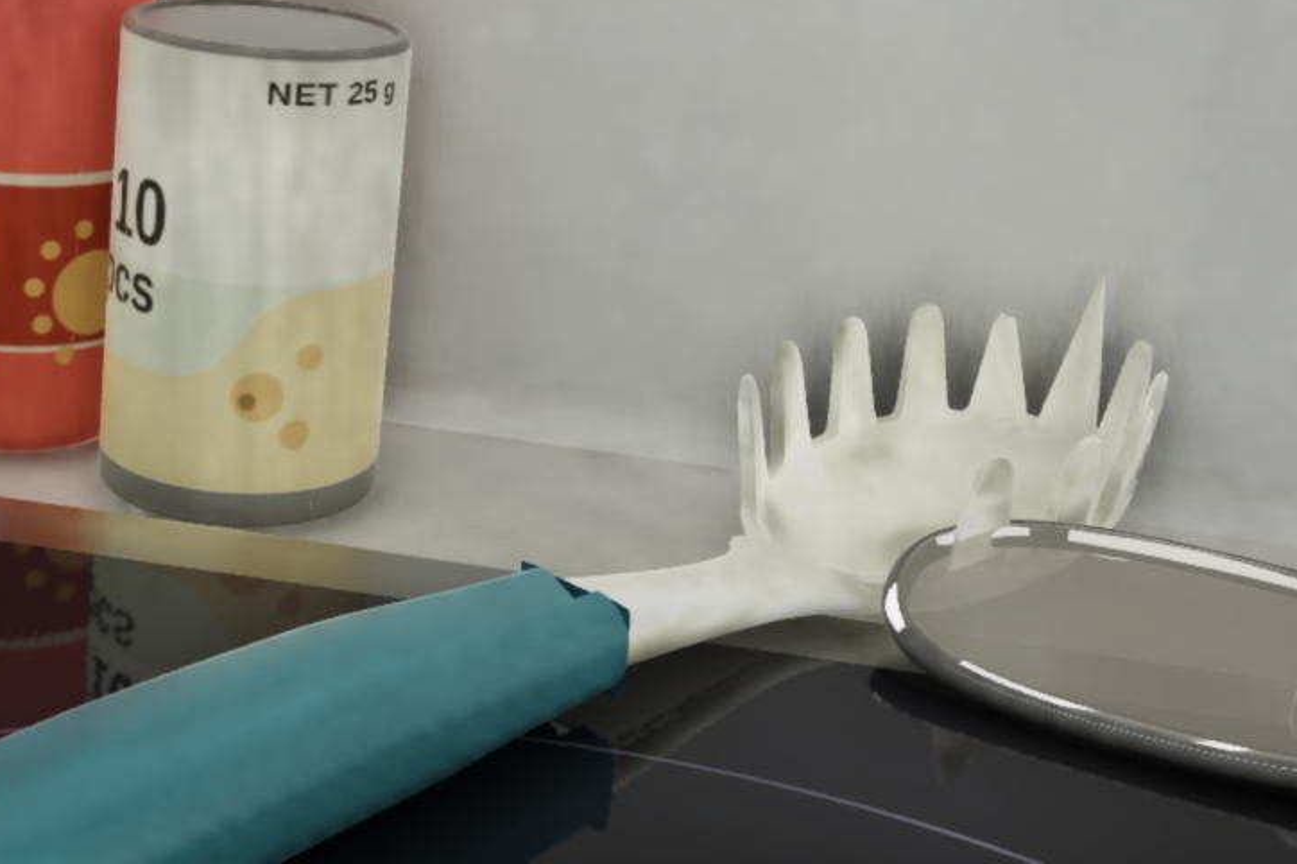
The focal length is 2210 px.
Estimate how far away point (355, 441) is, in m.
0.23
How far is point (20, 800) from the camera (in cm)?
13.6
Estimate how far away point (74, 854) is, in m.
0.13
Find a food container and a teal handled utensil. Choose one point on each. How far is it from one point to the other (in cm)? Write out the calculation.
Food container: pixel (206, 239), depth ≈ 21.3 cm
Teal handled utensil: pixel (823, 540), depth ≈ 22.4 cm
Gap across the image ≈ 6.8 cm
Depth gap = 22.4 - 21.3 = 1.1 cm
Distance = sqrt(gap across the image^2 + depth gap^2) = sqrt(6.8^2 + 1.1^2) = 6.9 cm
